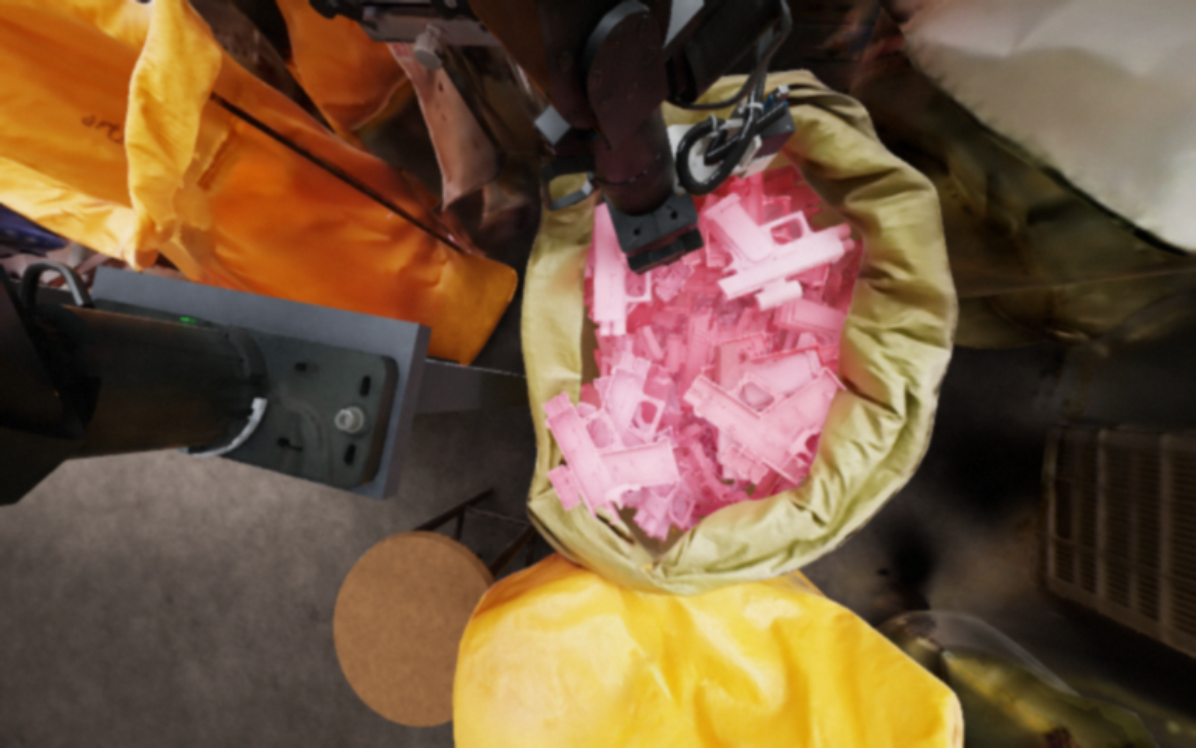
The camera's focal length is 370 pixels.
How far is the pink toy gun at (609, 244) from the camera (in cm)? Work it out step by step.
Physical size: about 11.9 cm
Edge pixels: (600, 205), (625, 310)
Size in pixels = sqrt((625 - 600)^2 + (310 - 205)^2) = 108 px
Distance = focal length * physical size / size in pixels = 370 * 11.9 / 108 = 40.8 cm
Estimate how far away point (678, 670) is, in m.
0.365
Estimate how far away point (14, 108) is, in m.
0.584
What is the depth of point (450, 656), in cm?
59.9
